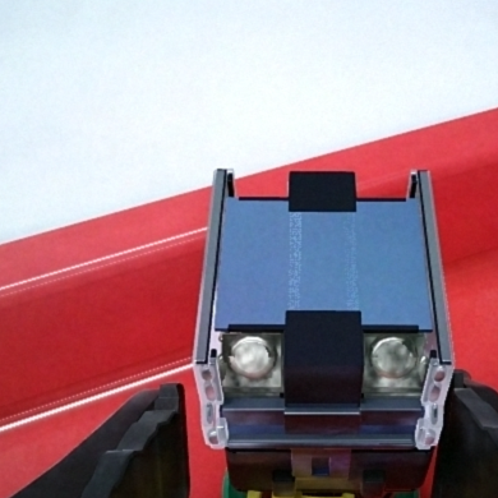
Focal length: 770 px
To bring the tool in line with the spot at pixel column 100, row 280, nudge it left.
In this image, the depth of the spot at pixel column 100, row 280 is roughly 15.7 centimetres.
